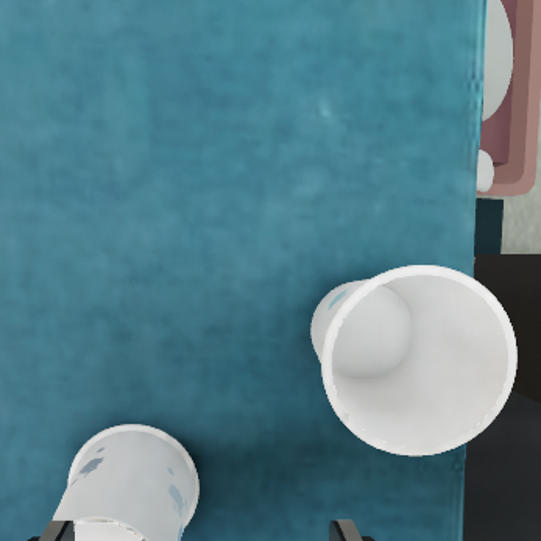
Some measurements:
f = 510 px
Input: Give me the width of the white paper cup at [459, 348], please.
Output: around 73mm
